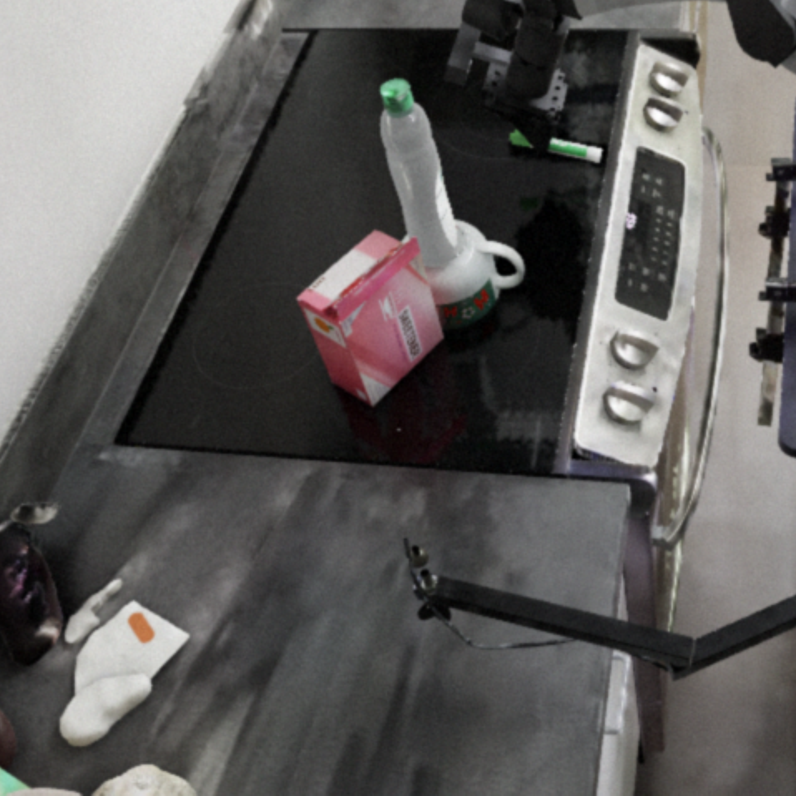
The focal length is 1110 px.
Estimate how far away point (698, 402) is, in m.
2.349
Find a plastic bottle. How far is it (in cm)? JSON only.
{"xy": [424, 173], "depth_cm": 117.0}
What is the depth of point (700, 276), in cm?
258.3
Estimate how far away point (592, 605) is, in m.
1.081
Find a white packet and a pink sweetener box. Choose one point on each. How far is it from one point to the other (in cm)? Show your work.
White packet: pixel (147, 645), depth ≈ 108.7 cm
Pink sweetener box: pixel (384, 318), depth ≈ 120.6 cm
Offset across the image ≈ 38.7 cm
Depth offset = 120.6 − 108.7 = 11.9 cm
Total distance = √(offset across the image² + depth offset²) = √(38.7² + 11.9²) = 40.5 cm
